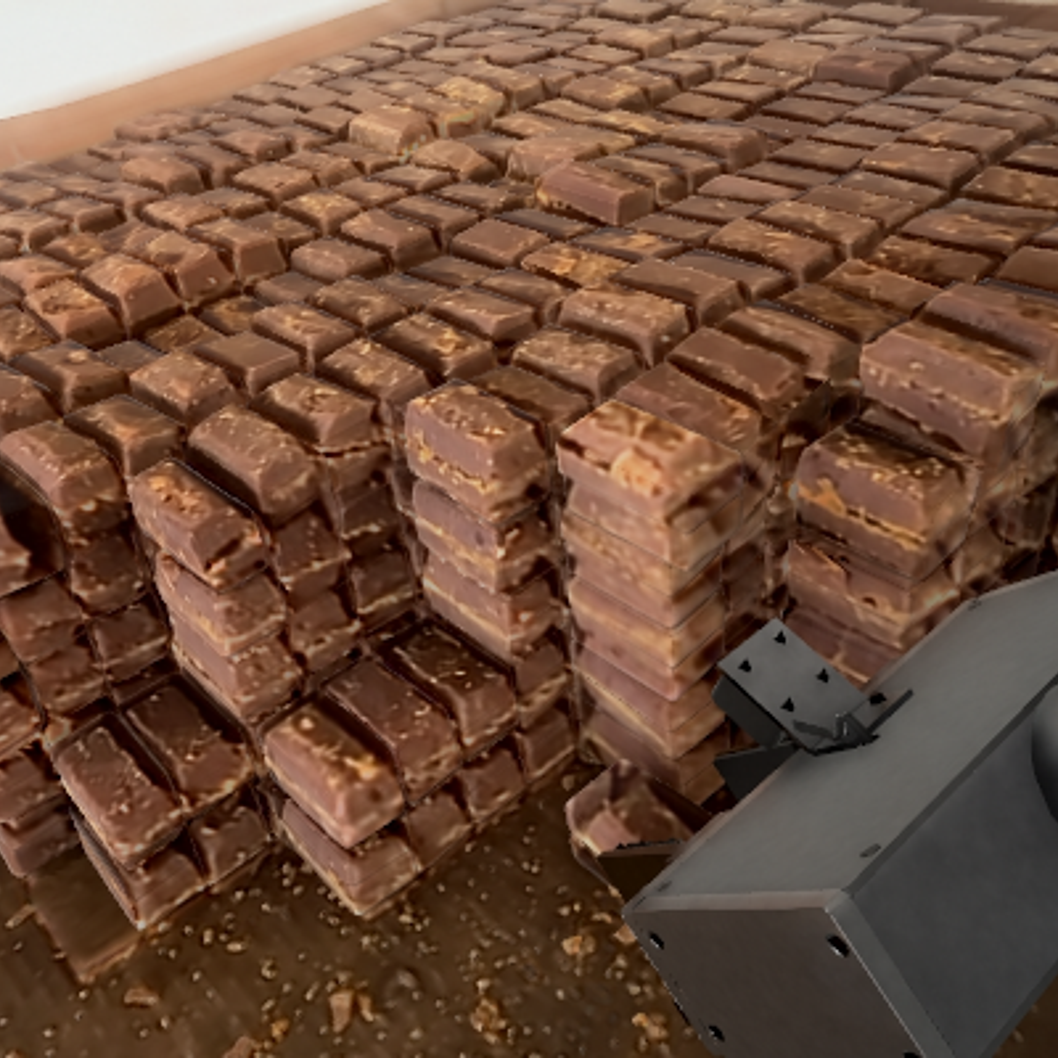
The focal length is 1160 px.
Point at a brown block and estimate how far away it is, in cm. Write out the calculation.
Location: (398, 726)
Edge pixels: (351, 662), (443, 780)
Span in pixels = √((443 - 351)² + (780 - 662)²) = 150 px
Actual span ≈ 6.1 cm
Distance = focal length × actual span / span in pixels = 1160 × 6.1 / 150 = 47.2 cm
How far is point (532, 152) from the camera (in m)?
0.623
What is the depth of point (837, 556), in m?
0.430
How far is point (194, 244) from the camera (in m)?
0.566
